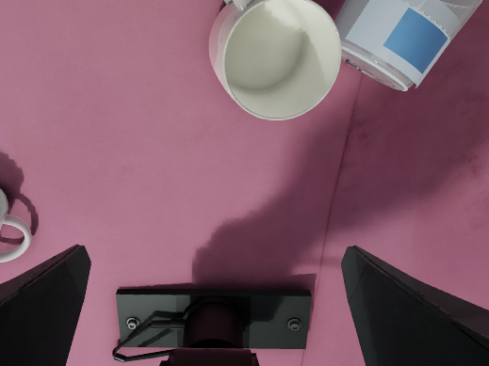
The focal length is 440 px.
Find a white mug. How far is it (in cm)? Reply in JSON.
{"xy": [257, 64], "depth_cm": 38.3}
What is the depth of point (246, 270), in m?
0.480
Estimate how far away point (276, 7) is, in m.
0.363
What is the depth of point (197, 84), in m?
0.394
